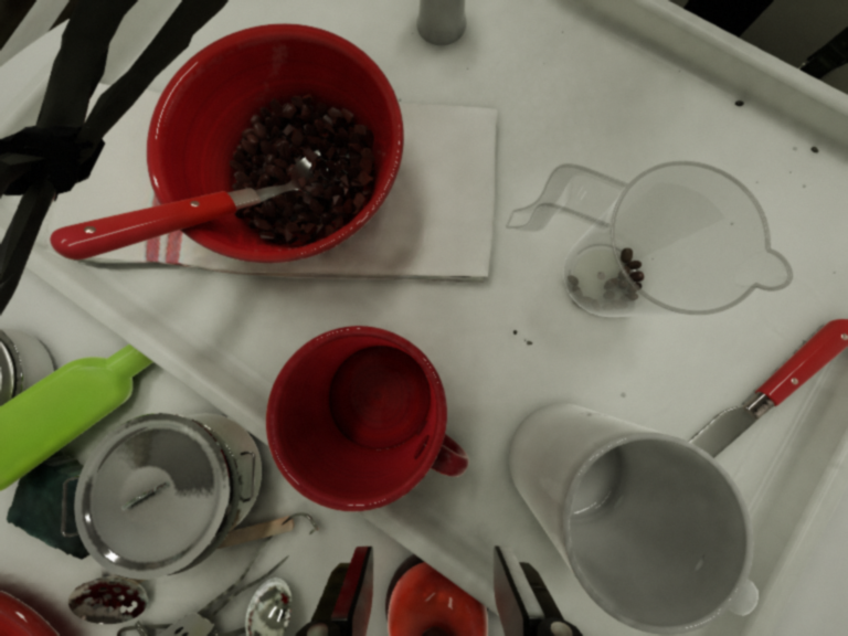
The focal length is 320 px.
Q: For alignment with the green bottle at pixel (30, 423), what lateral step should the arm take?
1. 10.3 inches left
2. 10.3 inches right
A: 1.
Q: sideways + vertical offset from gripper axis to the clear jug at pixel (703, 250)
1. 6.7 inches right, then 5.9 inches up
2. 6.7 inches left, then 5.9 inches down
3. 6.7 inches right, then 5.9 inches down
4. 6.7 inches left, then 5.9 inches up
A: 1.
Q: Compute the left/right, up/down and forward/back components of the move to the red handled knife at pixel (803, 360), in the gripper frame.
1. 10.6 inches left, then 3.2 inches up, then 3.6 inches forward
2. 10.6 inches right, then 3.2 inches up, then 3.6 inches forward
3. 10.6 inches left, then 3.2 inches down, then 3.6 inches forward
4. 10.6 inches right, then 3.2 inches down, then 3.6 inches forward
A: 2.
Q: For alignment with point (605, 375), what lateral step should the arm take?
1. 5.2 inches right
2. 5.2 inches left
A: 1.
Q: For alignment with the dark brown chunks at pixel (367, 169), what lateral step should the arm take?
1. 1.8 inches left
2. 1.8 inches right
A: 1.
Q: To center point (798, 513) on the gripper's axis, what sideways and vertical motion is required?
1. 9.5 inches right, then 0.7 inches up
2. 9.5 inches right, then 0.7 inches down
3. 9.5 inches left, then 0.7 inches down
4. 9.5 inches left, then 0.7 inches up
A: 2.
